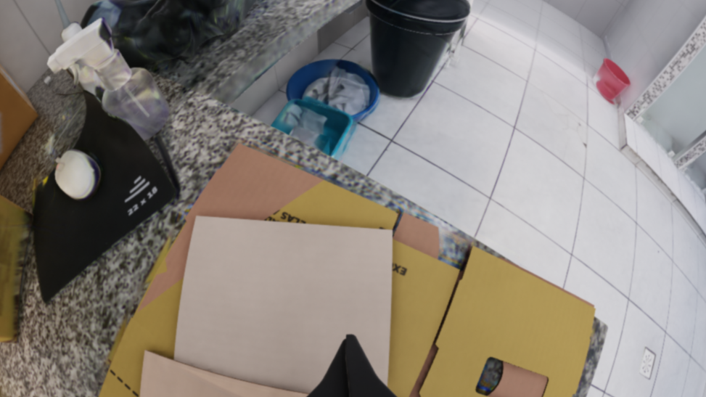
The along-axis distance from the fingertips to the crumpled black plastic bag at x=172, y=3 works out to 23.6 centimeters.
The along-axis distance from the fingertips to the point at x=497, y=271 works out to 11.2 centimeters.
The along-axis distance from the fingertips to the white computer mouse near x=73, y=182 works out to 13.1 centimeters.
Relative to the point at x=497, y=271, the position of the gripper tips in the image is lower.
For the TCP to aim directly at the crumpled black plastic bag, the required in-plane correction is 21.3 centimeters left and 24.1 centimeters up.
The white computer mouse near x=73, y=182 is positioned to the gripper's left.
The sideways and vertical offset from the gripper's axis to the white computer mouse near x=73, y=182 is 28.8 centimeters left and 4.5 centimeters up.
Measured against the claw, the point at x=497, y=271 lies right.
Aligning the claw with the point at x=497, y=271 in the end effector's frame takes 12.3 centimeters right and 3.4 centimeters down.
